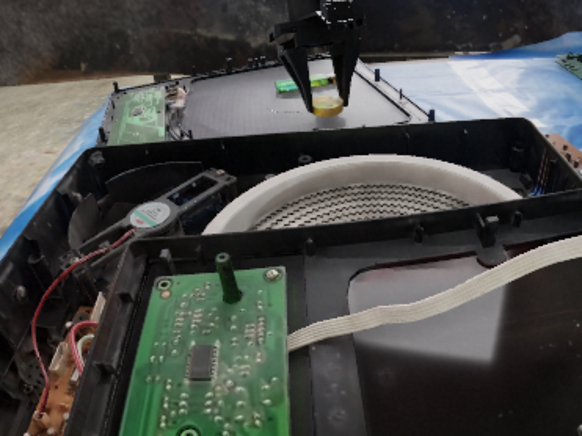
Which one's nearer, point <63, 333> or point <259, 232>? point <259, 232>
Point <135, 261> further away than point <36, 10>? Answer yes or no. no
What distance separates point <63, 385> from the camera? 240 mm
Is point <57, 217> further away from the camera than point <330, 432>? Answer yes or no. yes
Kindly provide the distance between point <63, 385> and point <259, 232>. 152 mm
